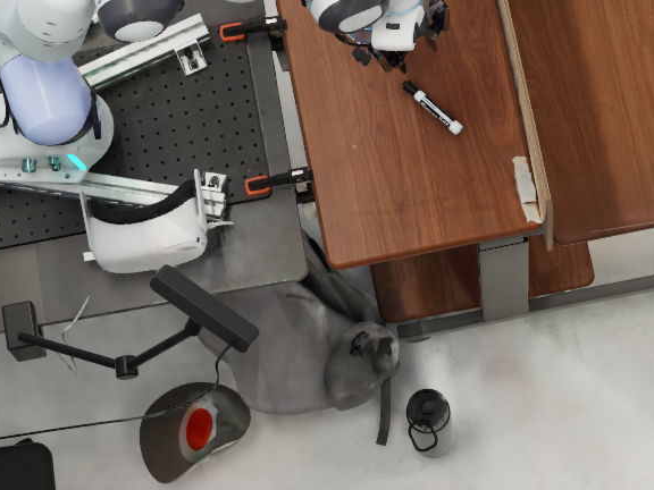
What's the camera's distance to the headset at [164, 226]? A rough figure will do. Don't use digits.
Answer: Four hundred forty-one centimetres
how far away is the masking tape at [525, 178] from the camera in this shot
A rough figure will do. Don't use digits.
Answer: Four hundred fifty-three centimetres
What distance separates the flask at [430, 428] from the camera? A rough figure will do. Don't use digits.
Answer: Four hundred ninety-four centimetres
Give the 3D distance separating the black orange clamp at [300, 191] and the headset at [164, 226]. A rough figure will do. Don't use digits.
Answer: Thirty centimetres
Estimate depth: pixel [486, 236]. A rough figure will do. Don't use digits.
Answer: Four hundred fifty-one centimetres
